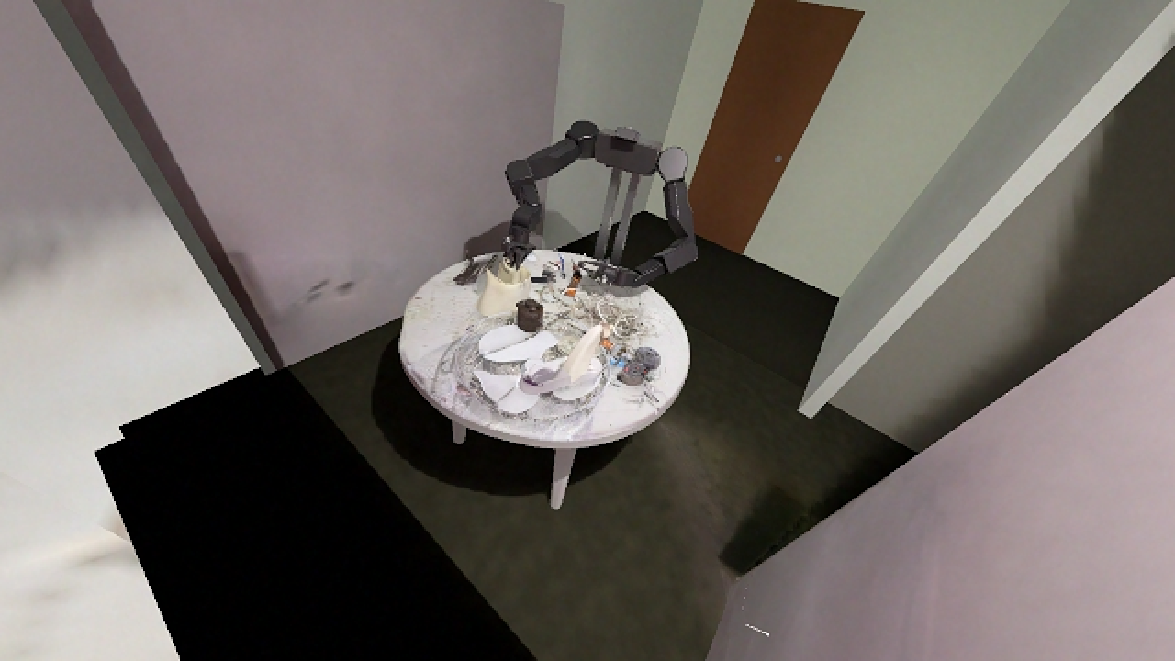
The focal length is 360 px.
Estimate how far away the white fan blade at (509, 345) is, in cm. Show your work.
Actual span ≈ 22.6 cm
Edges: (479, 340), (545, 352)
Apparent span = √((545 - 479)² + (352 - 340)²) = 67 px
Distance = focal length × actual span / apparent span = 360 × 22.6 / 67 = 121.4 cm
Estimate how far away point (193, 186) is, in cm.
133.9
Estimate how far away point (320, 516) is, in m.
1.46
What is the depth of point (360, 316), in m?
2.16
